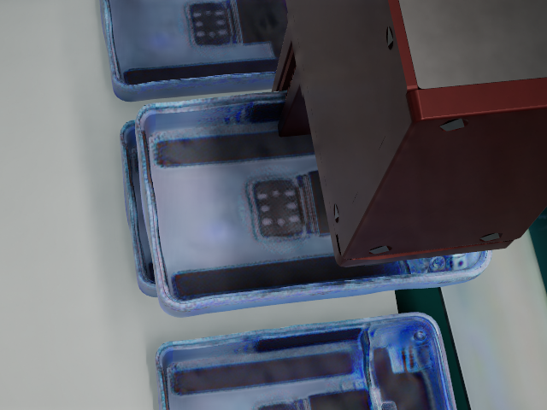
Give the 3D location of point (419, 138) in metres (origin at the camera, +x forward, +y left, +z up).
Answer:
(0.268, -0.027, 0.012)

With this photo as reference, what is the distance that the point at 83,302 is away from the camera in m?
0.502

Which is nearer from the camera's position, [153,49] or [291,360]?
[291,360]

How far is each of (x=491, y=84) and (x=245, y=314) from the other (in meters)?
0.257

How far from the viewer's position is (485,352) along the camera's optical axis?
51.8 centimetres

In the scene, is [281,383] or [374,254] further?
[281,383]

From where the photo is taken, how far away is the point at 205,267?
16.78 inches

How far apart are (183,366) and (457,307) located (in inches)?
4.09

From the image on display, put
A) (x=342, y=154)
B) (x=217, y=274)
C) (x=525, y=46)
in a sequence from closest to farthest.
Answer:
(x=525, y=46) < (x=342, y=154) < (x=217, y=274)

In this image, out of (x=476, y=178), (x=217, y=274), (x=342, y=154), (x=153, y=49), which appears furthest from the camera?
(x=153, y=49)

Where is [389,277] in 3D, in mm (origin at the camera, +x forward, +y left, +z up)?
(419, -34, -21)

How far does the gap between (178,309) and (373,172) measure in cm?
12.9

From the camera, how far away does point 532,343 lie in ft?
1.711

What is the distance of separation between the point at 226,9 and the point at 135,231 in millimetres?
103

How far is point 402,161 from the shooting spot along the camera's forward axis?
0.277 metres

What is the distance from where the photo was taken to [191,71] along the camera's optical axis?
0.538m

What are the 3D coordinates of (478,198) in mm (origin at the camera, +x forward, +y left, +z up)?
(306, -44, 1)

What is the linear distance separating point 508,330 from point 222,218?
0.462 feet

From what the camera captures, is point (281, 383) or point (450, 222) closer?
point (450, 222)

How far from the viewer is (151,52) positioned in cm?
54.1

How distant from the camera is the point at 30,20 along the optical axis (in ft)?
1.774

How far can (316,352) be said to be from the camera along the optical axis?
1.653 ft

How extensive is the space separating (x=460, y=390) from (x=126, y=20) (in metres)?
0.187
